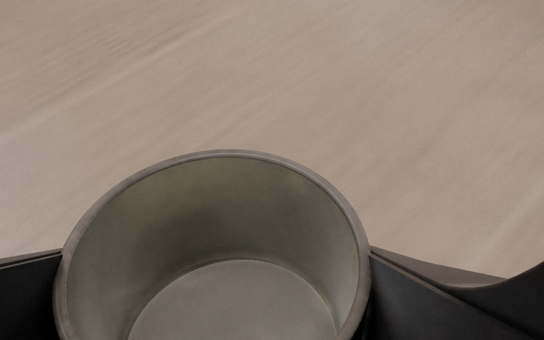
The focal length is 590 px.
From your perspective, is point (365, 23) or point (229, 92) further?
point (365, 23)

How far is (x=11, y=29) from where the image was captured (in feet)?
1.04

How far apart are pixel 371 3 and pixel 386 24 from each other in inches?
0.80

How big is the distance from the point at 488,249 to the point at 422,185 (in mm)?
37

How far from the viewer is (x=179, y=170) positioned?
0.407 feet

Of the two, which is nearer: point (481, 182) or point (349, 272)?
point (349, 272)

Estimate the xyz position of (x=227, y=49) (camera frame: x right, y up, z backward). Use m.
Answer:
(-0.023, 0.062, -0.301)

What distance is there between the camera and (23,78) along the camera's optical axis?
0.29 metres

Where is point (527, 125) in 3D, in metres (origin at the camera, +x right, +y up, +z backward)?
(0.115, 0.020, -0.260)

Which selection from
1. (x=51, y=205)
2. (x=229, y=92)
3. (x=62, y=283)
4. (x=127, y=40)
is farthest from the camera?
(x=127, y=40)

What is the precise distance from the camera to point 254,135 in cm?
26.0

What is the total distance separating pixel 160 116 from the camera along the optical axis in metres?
0.27

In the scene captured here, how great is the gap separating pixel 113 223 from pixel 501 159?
182 mm

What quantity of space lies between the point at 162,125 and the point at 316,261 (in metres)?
0.15

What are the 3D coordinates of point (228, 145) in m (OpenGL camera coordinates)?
(-0.019, 0.011, -0.256)

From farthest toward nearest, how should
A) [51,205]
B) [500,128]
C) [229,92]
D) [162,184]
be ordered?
[229,92], [500,128], [51,205], [162,184]

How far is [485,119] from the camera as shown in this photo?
263 millimetres

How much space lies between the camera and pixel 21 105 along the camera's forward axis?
10.90 inches

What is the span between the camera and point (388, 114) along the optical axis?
10.50 inches

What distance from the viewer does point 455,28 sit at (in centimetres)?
30.9

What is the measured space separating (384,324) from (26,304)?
57mm

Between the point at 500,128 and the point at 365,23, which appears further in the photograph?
the point at 365,23

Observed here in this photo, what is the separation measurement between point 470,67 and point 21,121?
0.704 ft
